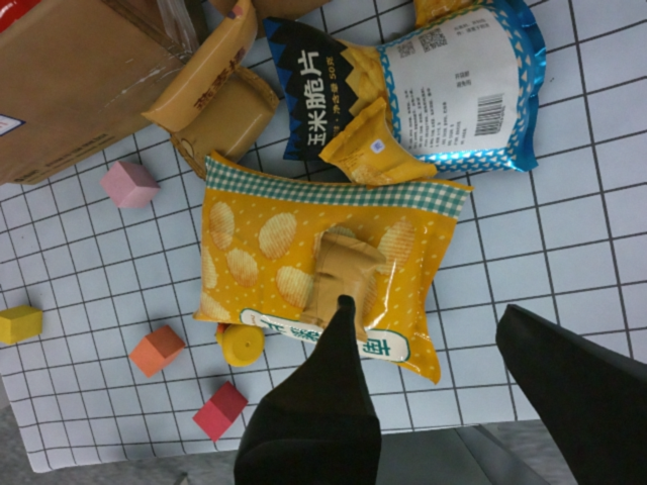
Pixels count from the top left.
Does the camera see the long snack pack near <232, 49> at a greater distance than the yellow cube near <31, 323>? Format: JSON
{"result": false}
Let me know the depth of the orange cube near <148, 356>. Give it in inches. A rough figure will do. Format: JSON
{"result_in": 13}
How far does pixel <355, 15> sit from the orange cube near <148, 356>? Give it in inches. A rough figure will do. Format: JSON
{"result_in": 16}
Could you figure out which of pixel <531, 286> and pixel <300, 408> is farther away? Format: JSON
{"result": "pixel <531, 286>"}
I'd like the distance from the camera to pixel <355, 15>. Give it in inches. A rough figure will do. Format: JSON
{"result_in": 11}
